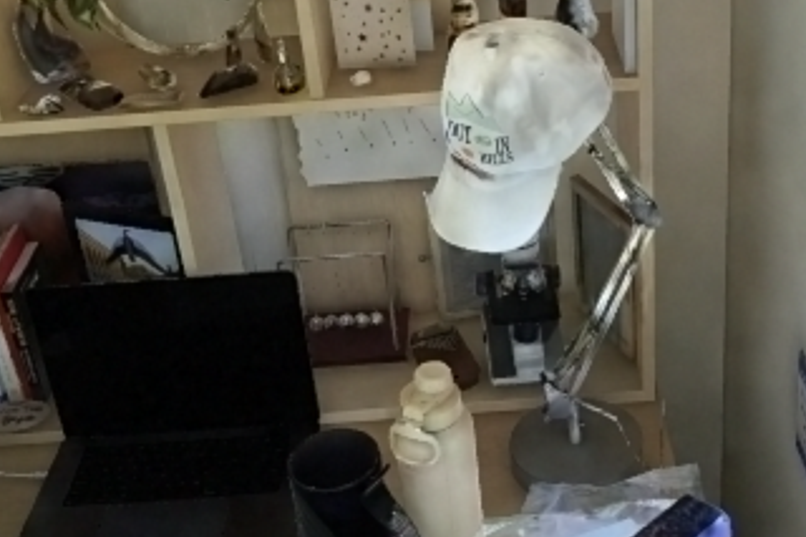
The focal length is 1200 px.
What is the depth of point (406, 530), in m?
1.313
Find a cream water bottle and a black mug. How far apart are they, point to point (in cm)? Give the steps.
Cream water bottle: at (442, 497), depth ≈ 133.9 cm
Black mug: at (321, 482), depth ≈ 140.0 cm
Offset in the image plane ≈ 14.3 cm
Depth offset = 140.0 - 133.9 = 6.1 cm
Total distance = √(offset in the image plane² + depth offset²) = √(14.3² + 6.1²) = 15.5 cm
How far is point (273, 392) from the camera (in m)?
1.633
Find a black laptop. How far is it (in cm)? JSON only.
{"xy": [217, 422], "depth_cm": 165.4}
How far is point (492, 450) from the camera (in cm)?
159.1
